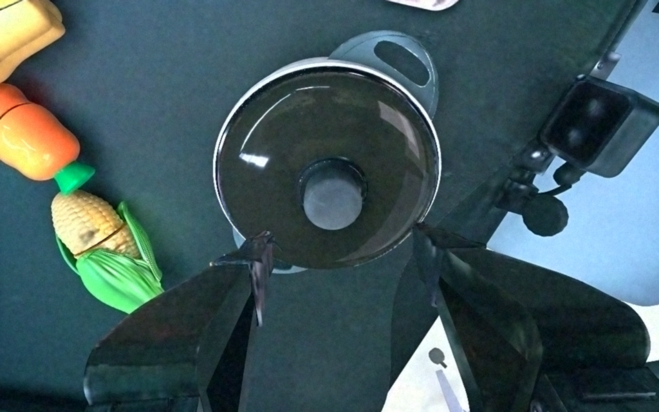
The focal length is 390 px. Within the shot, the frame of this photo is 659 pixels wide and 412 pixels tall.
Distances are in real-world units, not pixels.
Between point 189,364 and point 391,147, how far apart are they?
13.6 centimetres

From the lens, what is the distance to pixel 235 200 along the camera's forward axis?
19.1 centimetres

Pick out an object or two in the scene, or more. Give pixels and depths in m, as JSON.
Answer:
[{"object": "white pot", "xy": [428, 96], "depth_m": 0.190}, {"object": "toy corn leaf", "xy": [147, 255], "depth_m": 0.257}, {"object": "toy carrot", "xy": [42, 149], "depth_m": 0.209}, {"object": "dark pot lid", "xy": [315, 136], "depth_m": 0.175}]

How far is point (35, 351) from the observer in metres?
0.331

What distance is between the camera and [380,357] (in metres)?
0.356

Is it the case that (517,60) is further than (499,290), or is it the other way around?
(517,60)

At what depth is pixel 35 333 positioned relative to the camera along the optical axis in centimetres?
32.1

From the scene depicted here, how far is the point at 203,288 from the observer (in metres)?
0.095

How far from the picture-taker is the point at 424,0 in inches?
7.93

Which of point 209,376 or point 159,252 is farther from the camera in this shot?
point 159,252

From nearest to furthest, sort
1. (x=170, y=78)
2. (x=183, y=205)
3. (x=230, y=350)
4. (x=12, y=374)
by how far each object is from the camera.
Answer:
1. (x=230, y=350)
2. (x=170, y=78)
3. (x=183, y=205)
4. (x=12, y=374)

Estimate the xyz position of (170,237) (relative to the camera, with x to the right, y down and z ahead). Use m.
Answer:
(-0.115, 0.023, 0.280)

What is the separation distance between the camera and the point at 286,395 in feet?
1.241

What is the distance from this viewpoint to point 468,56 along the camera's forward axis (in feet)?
0.749

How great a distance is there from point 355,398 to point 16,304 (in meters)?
0.306

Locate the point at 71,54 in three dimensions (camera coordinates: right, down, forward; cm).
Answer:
(-14.4, -8.5, 21.7)

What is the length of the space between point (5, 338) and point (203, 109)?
0.269 m

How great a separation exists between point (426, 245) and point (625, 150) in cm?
15.9
